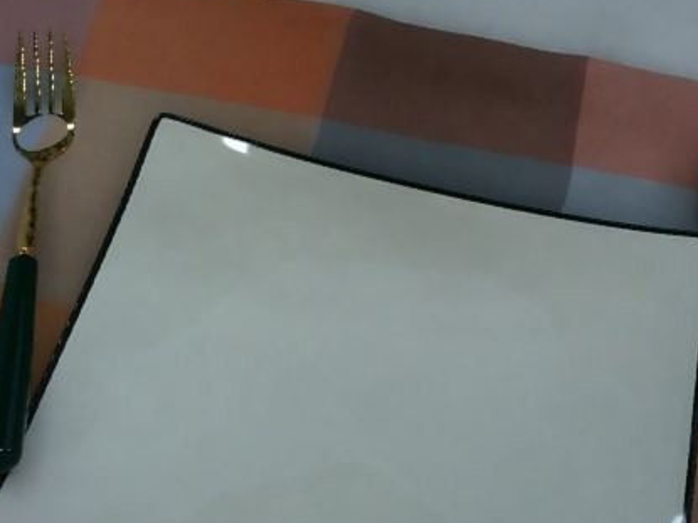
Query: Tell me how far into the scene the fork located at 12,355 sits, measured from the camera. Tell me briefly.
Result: The depth is 371 mm.
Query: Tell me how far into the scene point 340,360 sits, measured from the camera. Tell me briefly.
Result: The depth is 390 mm.
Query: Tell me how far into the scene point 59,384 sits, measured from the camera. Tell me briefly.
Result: The depth is 376 mm.
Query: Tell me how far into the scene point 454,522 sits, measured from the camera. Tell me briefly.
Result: The depth is 358 mm.
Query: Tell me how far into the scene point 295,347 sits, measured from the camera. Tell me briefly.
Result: The depth is 392 mm.
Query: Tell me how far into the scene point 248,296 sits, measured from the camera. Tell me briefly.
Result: The depth is 401 mm.
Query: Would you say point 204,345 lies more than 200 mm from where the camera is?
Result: Yes.
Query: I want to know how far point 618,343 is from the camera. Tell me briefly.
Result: 389 mm.
